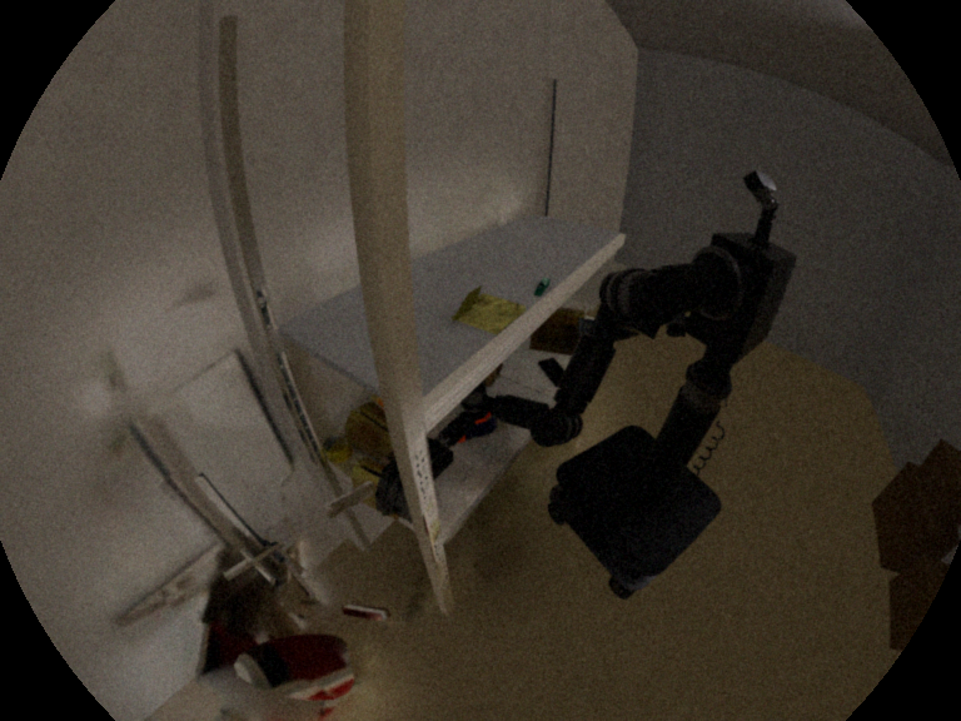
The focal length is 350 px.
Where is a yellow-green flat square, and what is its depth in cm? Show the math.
Location: (501, 309)
Edge pixels: (463, 301), (510, 323)
Size in pixels = √((510 − 463)² + (323 − 301)²) = 52 px
Actual size ≈ 11.5 cm
Depth = focal length × actual size / size in pixels = 350 × 11.5 / 52 = 77.4 cm
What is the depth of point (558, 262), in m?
1.12
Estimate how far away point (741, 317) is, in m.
0.67
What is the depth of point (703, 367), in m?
0.90
